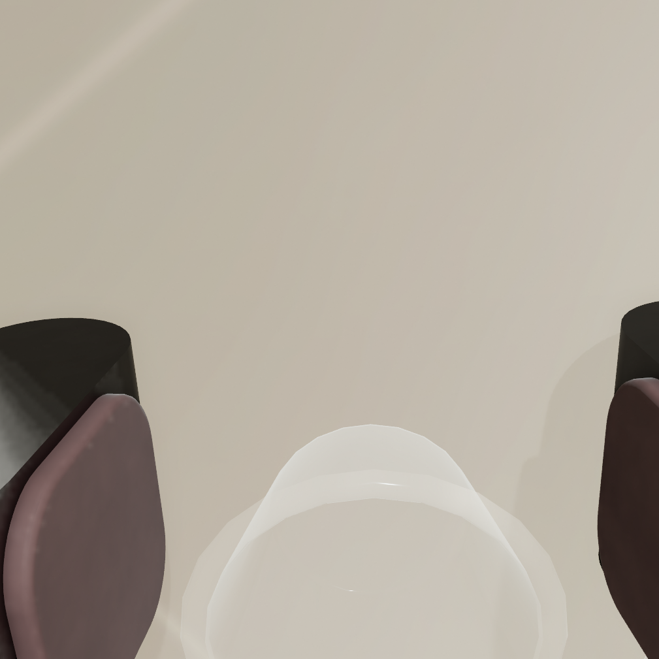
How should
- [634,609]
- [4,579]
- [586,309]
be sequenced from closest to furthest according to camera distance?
[4,579], [634,609], [586,309]

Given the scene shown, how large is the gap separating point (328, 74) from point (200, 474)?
0.194 ft

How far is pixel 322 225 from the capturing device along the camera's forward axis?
4.48 inches

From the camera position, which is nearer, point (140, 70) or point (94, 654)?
point (94, 654)

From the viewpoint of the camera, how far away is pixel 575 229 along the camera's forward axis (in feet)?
0.371

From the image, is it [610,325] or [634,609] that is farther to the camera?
[610,325]

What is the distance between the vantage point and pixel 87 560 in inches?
3.36

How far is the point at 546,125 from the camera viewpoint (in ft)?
0.356

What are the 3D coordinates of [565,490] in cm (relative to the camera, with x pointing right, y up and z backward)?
(3.5, -2.4, -12.8)

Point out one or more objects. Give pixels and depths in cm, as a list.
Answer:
- clear cup (408, 615): 12.9 cm

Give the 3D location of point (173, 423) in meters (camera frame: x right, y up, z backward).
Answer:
(-0.022, -0.013, -0.125)

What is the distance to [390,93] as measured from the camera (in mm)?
107

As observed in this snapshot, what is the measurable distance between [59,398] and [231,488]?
0.044 meters

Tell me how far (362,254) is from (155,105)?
0.032 metres

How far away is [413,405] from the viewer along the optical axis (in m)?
0.123

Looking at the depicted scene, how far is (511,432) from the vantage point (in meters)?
0.124

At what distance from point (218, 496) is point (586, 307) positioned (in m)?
0.059

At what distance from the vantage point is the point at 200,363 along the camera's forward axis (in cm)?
12.2
